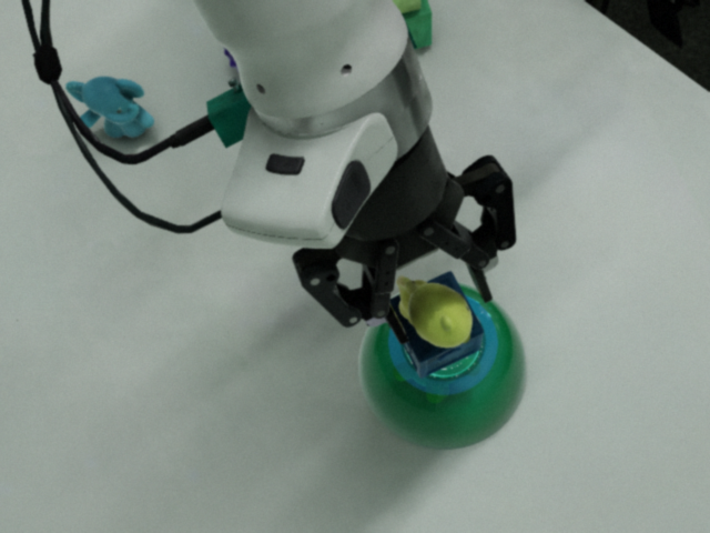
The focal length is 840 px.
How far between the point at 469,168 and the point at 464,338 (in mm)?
118

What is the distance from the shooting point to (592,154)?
2.688ft

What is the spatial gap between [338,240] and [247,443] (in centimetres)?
39.7

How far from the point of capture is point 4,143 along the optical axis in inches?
34.73

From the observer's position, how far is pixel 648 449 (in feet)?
2.353

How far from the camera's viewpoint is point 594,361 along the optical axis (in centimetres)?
74.8

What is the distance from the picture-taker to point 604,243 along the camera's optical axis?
786mm

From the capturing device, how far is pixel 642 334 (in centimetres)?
75.2

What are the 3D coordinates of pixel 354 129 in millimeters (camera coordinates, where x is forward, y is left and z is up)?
(397, 0, 64)

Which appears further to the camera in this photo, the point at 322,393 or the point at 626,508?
the point at 322,393

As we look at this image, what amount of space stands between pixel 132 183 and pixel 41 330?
0.169 metres

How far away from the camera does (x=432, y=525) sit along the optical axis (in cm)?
71.0

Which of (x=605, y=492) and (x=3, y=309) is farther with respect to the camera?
(x=3, y=309)

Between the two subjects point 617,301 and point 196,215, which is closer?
point 617,301

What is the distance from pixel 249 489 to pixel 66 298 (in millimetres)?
260

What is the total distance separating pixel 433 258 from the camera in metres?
0.796

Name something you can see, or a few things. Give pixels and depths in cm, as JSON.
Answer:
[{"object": "light blue toy", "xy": [112, 99], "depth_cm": 79.6}, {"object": "yellow toy", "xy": [432, 313], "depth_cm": 55.3}]

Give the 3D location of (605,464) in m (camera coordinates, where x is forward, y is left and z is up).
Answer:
(0.716, -0.212, -0.168)
